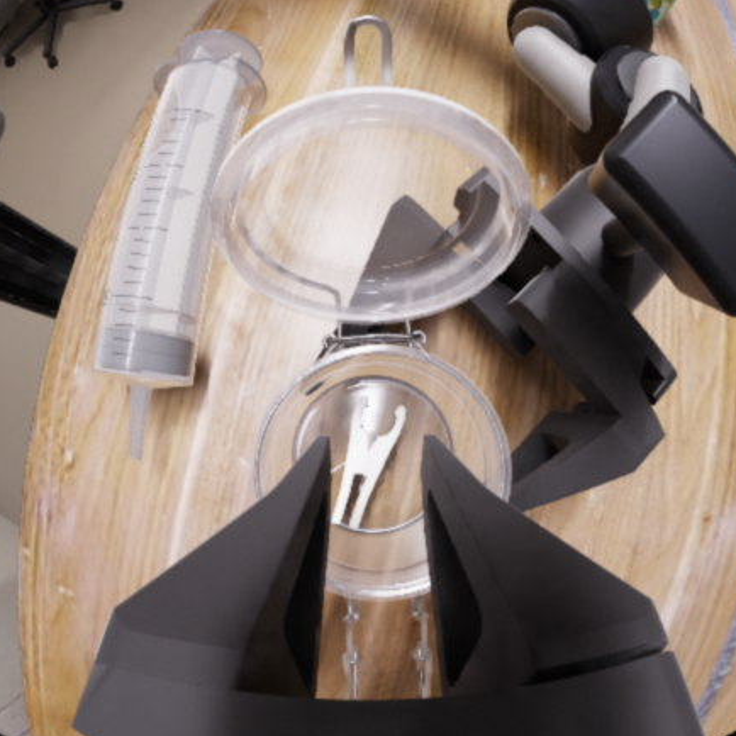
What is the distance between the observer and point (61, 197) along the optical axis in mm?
1134

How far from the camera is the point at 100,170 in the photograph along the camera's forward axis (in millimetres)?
1141

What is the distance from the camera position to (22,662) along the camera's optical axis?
19.0cm

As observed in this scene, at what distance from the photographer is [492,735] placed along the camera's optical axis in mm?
33

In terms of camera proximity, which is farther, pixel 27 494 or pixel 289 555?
pixel 27 494

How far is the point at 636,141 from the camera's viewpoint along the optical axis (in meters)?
0.060

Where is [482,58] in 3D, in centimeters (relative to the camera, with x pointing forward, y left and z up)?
(22.8, -7.3, 19.8)

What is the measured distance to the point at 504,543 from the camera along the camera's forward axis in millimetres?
61

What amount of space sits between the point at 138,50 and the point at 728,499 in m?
1.943

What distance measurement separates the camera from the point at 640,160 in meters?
0.061

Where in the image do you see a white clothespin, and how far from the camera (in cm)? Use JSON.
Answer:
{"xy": [382, 445], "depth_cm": 18.9}

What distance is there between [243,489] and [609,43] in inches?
10.85

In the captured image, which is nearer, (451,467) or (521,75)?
(451,467)

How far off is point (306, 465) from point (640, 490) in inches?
7.91

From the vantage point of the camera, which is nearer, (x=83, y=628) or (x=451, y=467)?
(x=451, y=467)

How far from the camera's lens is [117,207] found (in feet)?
0.716

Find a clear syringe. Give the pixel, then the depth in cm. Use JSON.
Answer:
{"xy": [167, 287], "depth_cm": 16.9}

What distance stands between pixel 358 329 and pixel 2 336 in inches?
59.74

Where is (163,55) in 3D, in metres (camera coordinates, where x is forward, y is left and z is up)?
(1.187, 0.744, 1.113)
